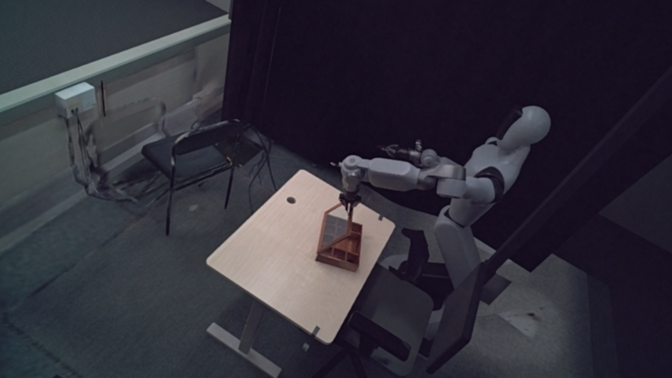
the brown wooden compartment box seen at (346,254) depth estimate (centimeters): 180
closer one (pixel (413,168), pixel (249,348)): pixel (413,168)
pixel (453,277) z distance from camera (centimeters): 213
